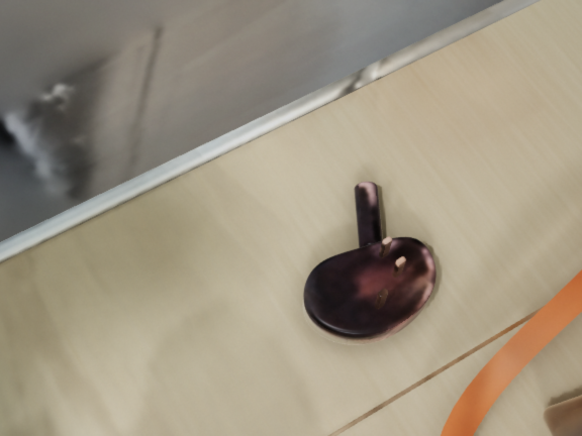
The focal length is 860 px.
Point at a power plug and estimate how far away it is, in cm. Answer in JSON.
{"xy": [344, 311], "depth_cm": 42.2}
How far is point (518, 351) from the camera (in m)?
0.410
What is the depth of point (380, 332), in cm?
42.0
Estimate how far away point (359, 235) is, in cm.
44.9
